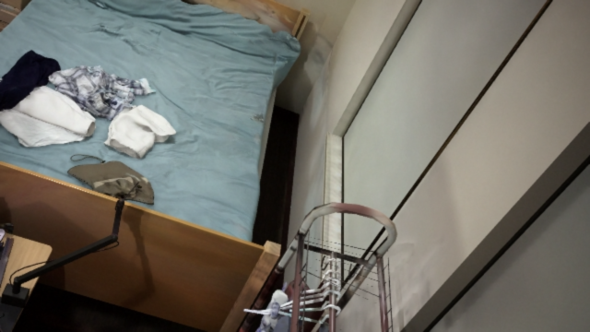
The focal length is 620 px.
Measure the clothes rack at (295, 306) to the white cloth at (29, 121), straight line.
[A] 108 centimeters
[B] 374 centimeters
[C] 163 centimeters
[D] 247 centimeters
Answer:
[C] 163 centimeters
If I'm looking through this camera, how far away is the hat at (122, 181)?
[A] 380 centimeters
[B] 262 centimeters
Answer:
[B] 262 centimeters
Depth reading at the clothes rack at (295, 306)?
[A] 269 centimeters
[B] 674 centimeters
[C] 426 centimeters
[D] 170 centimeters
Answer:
[D] 170 centimeters
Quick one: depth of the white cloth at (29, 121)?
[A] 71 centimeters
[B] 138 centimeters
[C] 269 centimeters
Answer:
[C] 269 centimeters
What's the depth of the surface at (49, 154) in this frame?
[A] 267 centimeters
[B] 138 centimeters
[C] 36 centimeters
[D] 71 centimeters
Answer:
[A] 267 centimeters
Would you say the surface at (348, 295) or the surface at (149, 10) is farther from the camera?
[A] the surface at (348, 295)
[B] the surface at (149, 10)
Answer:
[B] the surface at (149, 10)
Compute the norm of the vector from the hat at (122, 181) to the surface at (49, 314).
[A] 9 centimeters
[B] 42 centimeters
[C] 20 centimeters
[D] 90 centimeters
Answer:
[D] 90 centimeters
